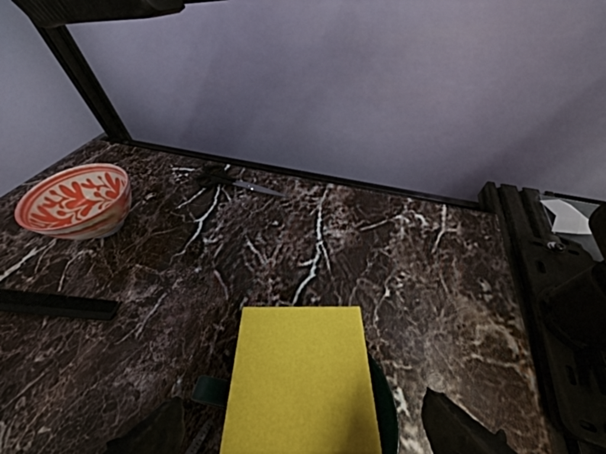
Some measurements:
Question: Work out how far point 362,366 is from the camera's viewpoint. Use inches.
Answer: around 4.9 inches

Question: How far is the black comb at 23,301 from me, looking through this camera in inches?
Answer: around 10.4 inches

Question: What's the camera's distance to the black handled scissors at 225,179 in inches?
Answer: around 15.4 inches

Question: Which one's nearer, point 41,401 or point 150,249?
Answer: point 41,401

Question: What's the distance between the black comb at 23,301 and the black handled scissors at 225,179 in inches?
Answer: around 10.5 inches

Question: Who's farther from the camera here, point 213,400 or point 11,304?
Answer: point 11,304

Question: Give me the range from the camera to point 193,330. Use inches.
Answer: around 9.7 inches

